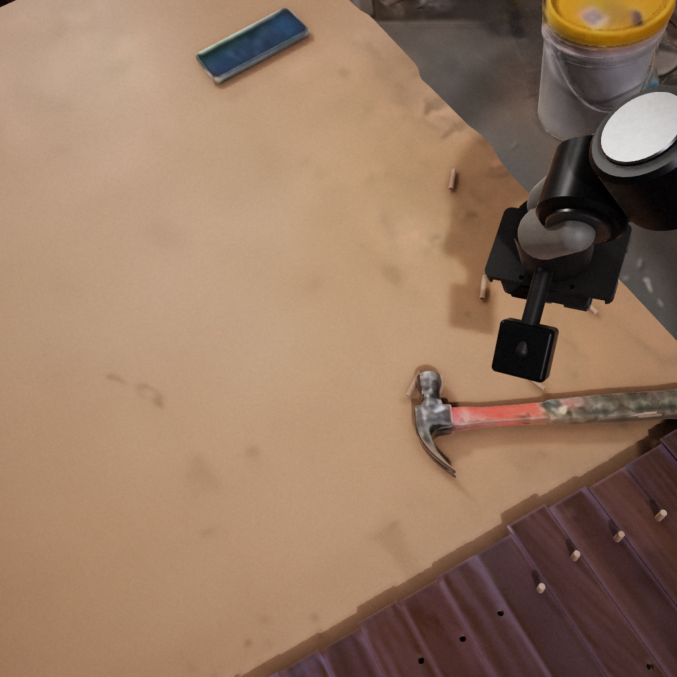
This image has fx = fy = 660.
**Can you tell me whether the blue phone near (254, 45) or the spot at pixel (658, 504) is closer to the camera?**
The spot at pixel (658, 504).

**Distance, the brown slat near (457, 647) to the blue phone near (254, 45) in centimeters?**
Approximately 85.7 cm.

**Can you tell me whether the brown slat near (457, 647) or the spot at pixel (285, 122) is closer to the camera?**
The brown slat near (457, 647).

**I'd like the distance from the camera to the spot at pixel (648, 240). Use centimeters.**
Approximately 172.8 cm.

